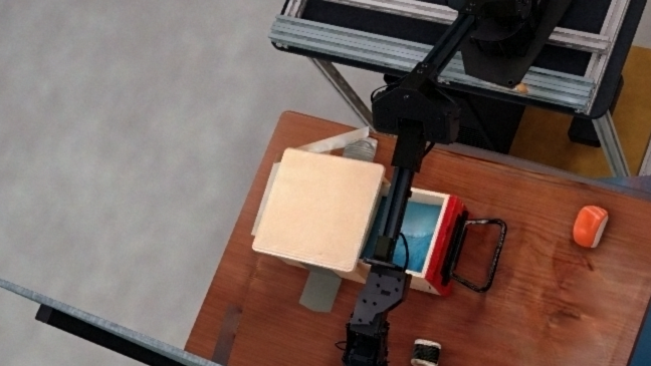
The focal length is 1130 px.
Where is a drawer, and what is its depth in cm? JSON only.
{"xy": [449, 226], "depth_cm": 148.4}
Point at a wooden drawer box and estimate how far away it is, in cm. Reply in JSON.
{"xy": [308, 226], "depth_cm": 153.9}
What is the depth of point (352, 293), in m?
1.600
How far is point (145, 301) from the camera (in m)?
2.543
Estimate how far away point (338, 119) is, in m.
2.499
